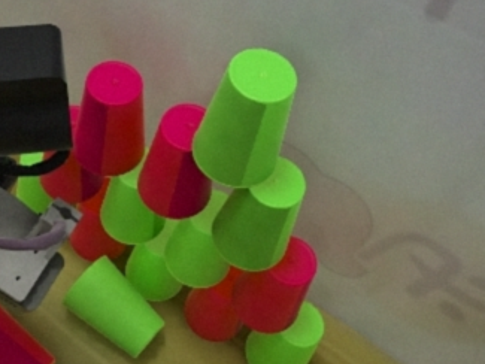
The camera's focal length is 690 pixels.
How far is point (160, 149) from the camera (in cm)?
49.3
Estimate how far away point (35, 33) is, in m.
0.35
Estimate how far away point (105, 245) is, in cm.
67.0
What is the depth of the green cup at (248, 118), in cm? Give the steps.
Physical size: about 5.1 cm
Edges: (207, 108), (286, 128)
Size in pixels = sqrt((286 - 207)^2 + (128 - 108)^2) = 81 px
Distance from the camera = focal length * physical size / size in pixels = 690 * 5.1 / 81 = 43.4 cm
